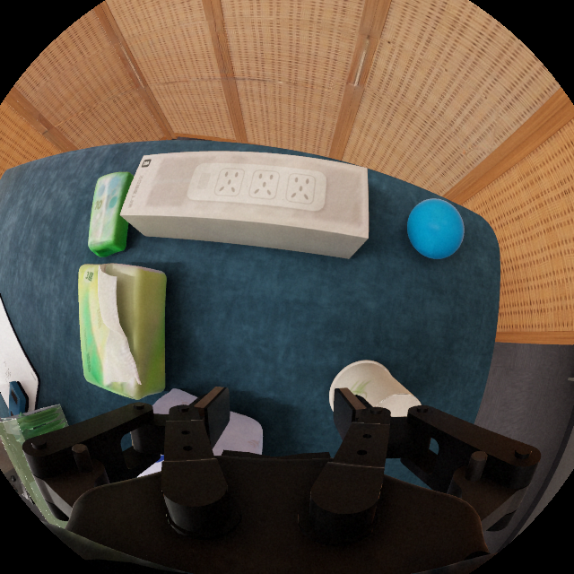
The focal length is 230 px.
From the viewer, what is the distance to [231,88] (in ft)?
2.287

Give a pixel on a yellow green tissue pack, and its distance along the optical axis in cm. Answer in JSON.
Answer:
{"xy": [128, 291], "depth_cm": 18.5}

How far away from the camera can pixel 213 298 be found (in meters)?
0.241

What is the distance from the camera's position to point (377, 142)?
28.24 inches

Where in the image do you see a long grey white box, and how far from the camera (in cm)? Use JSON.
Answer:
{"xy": [320, 217], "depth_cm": 19.1}

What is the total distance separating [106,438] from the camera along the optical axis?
0.153ft

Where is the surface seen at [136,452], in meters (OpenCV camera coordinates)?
(-0.061, 0.067, 0.064)

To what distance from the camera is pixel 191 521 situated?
0.072ft

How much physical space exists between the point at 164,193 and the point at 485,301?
1.352ft

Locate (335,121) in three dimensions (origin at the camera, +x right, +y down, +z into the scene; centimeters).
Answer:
(19.5, -65.9, 75.8)

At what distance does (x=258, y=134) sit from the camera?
0.972 metres

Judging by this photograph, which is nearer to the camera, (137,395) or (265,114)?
(137,395)

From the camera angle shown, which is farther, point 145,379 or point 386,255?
point 386,255

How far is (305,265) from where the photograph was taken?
246 millimetres

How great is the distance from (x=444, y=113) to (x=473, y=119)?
9.1 cm

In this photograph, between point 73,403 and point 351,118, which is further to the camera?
point 351,118

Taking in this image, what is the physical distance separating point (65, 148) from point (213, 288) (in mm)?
1291

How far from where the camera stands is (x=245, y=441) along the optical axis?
168mm

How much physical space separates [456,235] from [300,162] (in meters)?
0.170
